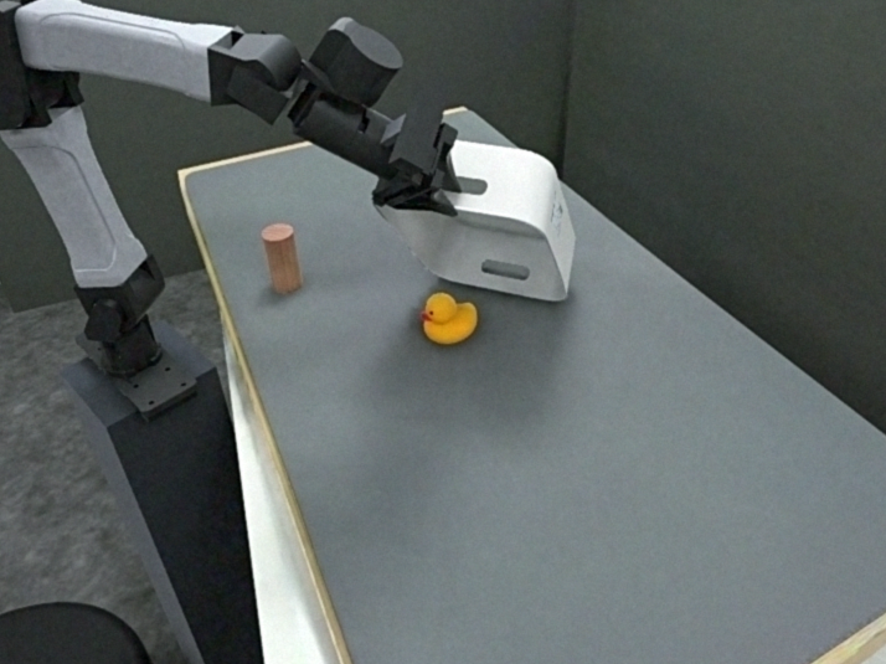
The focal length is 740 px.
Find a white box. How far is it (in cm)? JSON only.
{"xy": [529, 221], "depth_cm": 80.7}
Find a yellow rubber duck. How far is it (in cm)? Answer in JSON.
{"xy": [442, 307], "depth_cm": 95.1}
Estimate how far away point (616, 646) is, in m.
0.646
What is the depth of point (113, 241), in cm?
82.1
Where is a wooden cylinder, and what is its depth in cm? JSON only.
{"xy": [283, 247], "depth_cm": 103.3}
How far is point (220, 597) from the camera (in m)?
1.114
